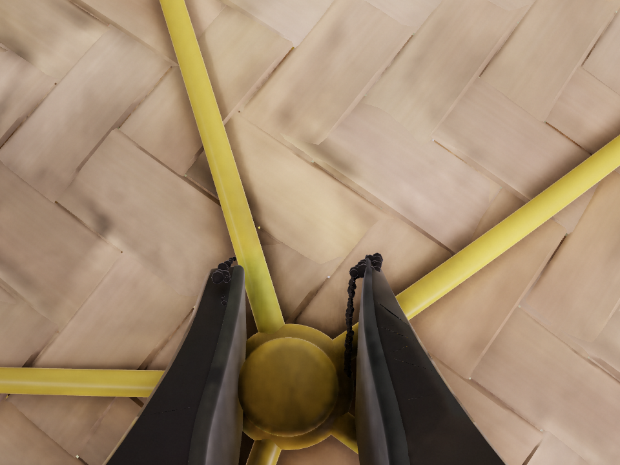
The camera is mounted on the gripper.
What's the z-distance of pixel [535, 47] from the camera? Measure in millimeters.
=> About 172 millimeters.
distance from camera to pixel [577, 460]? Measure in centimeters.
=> About 15.3 centimeters.
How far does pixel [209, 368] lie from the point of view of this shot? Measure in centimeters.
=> About 11.9 centimeters.
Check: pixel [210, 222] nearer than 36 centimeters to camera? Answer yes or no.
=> Yes.
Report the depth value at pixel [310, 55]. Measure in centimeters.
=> About 16.6 centimeters.
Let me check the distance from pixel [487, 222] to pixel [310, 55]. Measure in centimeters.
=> About 4.1 centimeters.
